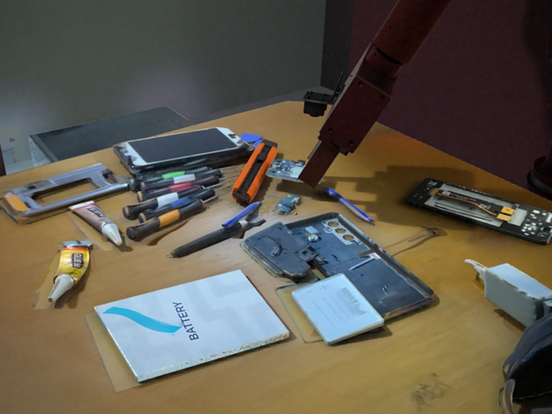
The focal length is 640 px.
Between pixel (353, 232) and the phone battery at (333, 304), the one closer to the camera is the phone battery at (333, 304).
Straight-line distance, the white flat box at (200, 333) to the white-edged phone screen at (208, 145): 353 mm.
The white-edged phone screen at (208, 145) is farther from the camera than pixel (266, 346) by 299 mm.
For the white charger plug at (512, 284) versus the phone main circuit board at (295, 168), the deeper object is the phone main circuit board.
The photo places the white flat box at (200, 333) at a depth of 534 mm.
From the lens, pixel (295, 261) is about 625 mm away.
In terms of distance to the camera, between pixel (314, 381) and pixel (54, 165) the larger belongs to pixel (54, 165).
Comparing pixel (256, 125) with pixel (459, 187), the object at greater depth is pixel (256, 125).
